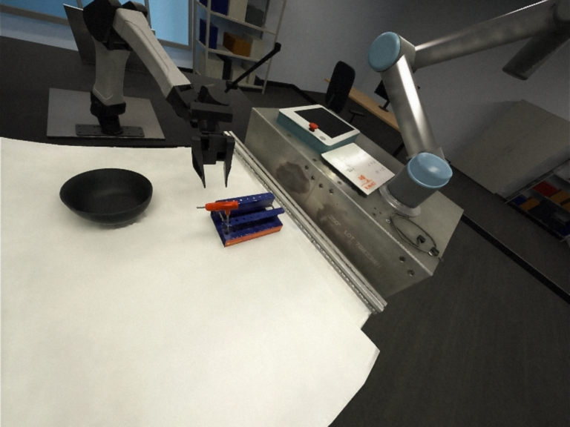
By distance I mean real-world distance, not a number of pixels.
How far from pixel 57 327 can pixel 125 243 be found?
0.600 ft

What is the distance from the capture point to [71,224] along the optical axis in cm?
45.7

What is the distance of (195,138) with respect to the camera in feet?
1.506

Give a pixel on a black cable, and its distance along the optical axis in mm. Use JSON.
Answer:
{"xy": [421, 239], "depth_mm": 547}

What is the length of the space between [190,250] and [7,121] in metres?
0.780

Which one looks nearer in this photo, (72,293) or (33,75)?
(72,293)

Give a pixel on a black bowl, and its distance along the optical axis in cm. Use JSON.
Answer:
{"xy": [95, 205], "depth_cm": 50.6}

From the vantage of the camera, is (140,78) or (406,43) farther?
(140,78)

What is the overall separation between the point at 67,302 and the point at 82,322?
0.048 m

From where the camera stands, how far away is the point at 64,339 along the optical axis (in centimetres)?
33.7

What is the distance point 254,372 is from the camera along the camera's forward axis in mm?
399

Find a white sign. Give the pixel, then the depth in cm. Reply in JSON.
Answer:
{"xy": [347, 156], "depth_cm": 69.9}

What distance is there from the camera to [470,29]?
0.602 m

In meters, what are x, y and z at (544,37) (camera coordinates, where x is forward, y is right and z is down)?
(0.569, 0.743, -0.505)

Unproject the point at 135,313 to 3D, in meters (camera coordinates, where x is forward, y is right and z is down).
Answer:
(0.397, -0.299, 0.199)

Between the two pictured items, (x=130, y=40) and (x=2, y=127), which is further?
(x=2, y=127)

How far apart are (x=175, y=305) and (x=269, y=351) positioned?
22.6 cm

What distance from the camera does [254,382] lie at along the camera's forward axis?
38.9cm

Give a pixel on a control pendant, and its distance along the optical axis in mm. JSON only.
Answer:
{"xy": [328, 136], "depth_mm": 707}

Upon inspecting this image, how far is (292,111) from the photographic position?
741mm

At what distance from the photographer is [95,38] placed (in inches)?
19.69
